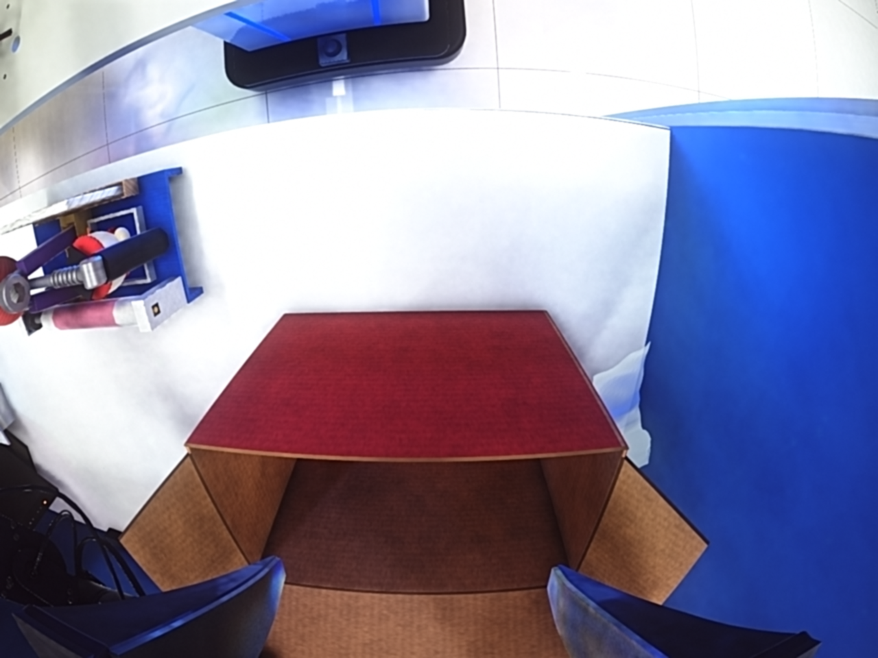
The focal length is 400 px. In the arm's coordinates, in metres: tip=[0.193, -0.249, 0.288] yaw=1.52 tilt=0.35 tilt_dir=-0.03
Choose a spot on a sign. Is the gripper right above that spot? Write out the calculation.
Sign: at (11, 227)
Spot straight below the gripper: (426, 301)
Offset right in the picture ≈ -0.314 m
Offset up in the picture ≈ 0.110 m
Picture right, in the arm's axes = (cos(yaw), sin(yaw)) = (cos(1.52), sin(1.52)) = (0.051, 0.999)
Picture up, in the arm's axes = (-sin(yaw), cos(yaw)) = (-0.999, 0.051)
Move = offset right * picture right + offset up * picture up = -0.314 * (0.051, 0.999) + 0.110 * (-0.999, 0.051) = (-0.126, -0.308) m
Target = tip + move = (0.193, -0.249) + (-0.126, -0.308) = (0.067, -0.557) m
Distance to move = sqrt((-0.126)^2 + (-0.308)^2) = 0.333 m
Lined up (within 0.02 m)? 0.333 >= 0.02, so no
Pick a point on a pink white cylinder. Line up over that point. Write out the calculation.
Pink white cylinder: at (123, 314)
Spot straight below the gripper: (426, 301)
Offset right in the picture ≈ -0.222 m
Offset up in the picture ≈ 0.025 m, after correcting for the viewing angle (in raw pixels, the point is below the landing spot)
Picture right, in the arm's axes = (cos(yaw), sin(yaw)) = (cos(1.52), sin(1.52)) = (0.051, 0.999)
Picture up, in the arm's axes = (-sin(yaw), cos(yaw)) = (-0.999, 0.051)
Move = offset right * picture right + offset up * picture up = -0.222 * (0.051, 0.999) + 0.025 * (-0.999, 0.051) = (-0.036, -0.221) m
Target = tip + move = (0.193, -0.249) + (-0.036, -0.221) = (0.157, -0.470) m
Distance to move = sqrt((-0.036)^2 + (-0.221)^2) = 0.224 m
Lined up before the move (within 0.02 m)? 0.224 >= 0.02, so no
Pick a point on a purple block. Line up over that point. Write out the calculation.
Purple block: at (24, 300)
Spot straight below the gripper: (426, 301)
Offset right in the picture ≈ -0.293 m
Offset up in the picture ≈ 0.056 m
Picture right, in the arm's axes = (cos(yaw), sin(yaw)) = (cos(1.52), sin(1.52)) = (0.051, 0.999)
Picture up, in the arm's axes = (-sin(yaw), cos(yaw)) = (-0.999, 0.051)
Move = offset right * picture right + offset up * picture up = -0.293 * (0.051, 0.999) + 0.056 * (-0.999, 0.051) = (-0.071, -0.290) m
Target = tip + move = (0.193, -0.249) + (-0.071, -0.290) = (0.122, -0.539) m
Distance to move = sqrt((-0.071)^2 + (-0.290)^2) = 0.299 m
Lined up before the move (within 0.02 m)? 0.299 >= 0.02, so no
